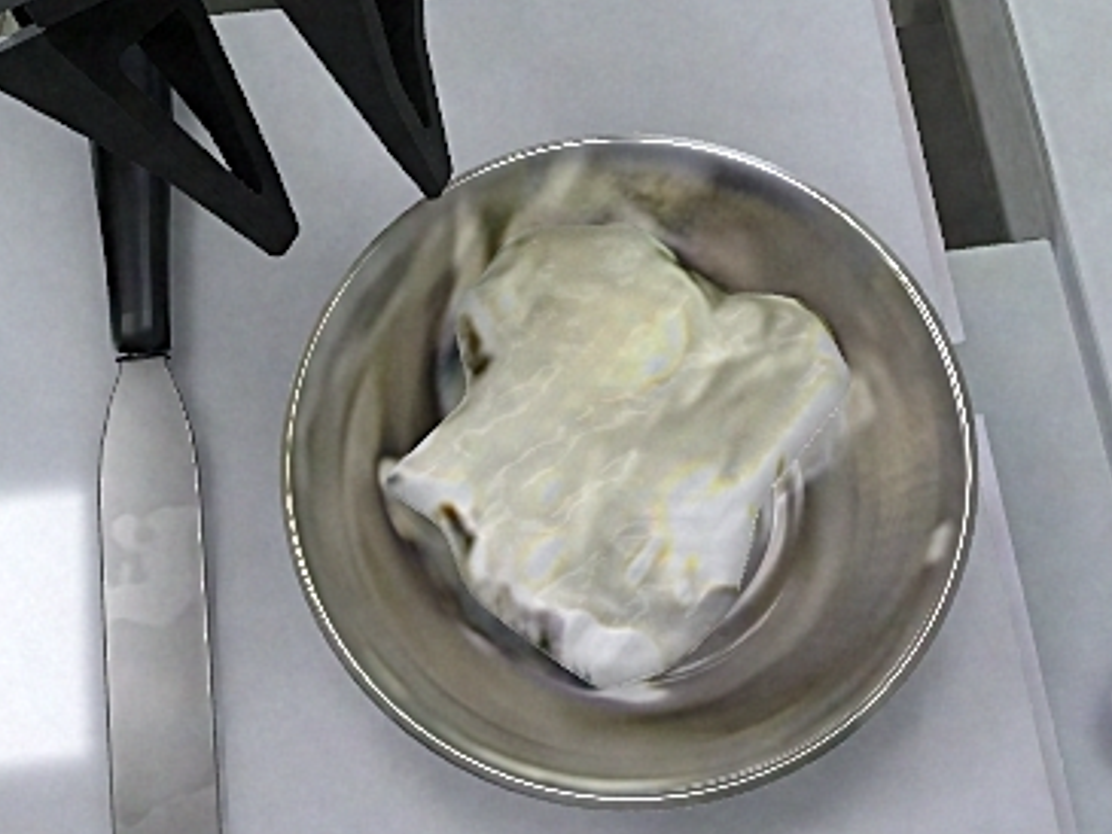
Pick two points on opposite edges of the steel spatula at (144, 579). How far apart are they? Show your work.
Actual span ≈ 3.2 cm
Edge pixels: (100, 582), (206, 577)
Apparent span = sqrt((206 - 100)^2 + (582 - 577)^2) = 106 px
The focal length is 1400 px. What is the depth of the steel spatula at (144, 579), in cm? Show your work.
Depth = focal length * actual span / apparent span = 1400 * 3.2 / 106 = 42.3 cm
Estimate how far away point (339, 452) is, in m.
0.40
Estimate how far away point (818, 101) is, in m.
0.50
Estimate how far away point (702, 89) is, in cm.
50.4
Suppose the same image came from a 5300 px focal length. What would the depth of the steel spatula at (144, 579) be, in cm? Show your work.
Depth = focal length * actual span / apparent span = 5300 * 3.2 / 106 = 160.0 cm
